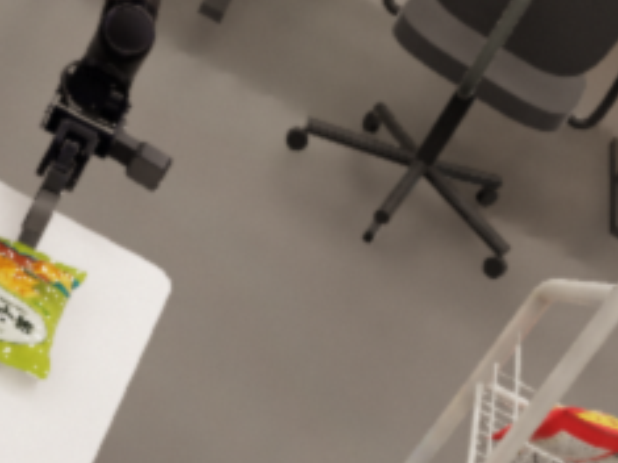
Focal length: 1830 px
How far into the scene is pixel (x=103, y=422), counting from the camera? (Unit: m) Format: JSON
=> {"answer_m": 2.10}
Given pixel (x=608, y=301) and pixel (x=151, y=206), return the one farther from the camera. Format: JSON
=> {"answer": "pixel (x=151, y=206)"}
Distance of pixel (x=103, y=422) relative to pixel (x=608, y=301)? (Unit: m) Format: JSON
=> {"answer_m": 0.61}
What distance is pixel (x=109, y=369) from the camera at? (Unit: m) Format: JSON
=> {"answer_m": 2.19}
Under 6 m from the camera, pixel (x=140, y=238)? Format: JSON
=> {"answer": true}
